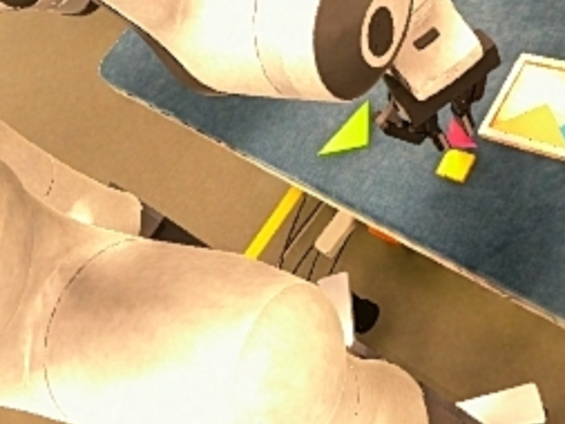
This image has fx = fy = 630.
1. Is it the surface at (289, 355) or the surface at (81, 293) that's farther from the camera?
the surface at (81, 293)
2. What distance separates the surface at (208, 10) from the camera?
0.45 m
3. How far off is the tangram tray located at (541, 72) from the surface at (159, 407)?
0.60 m
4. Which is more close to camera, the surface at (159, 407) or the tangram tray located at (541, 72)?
the surface at (159, 407)
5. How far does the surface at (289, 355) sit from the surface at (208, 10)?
0.27 m
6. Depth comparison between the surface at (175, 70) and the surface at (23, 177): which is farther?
the surface at (23, 177)
